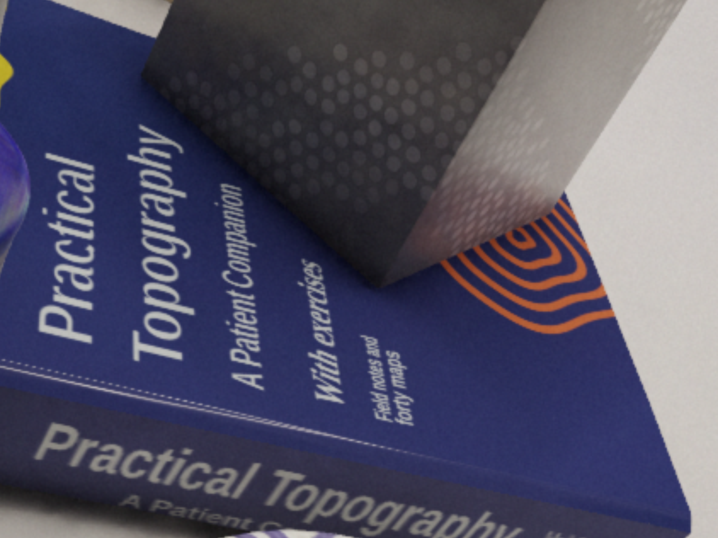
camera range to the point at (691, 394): 56.3 centimetres
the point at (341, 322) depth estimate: 42.0 centimetres
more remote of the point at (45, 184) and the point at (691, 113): The point at (691, 113)
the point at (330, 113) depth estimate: 43.2 centimetres
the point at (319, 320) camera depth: 41.6 centimetres
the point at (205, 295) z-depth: 40.2 centimetres
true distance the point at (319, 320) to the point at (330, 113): 6.4 centimetres
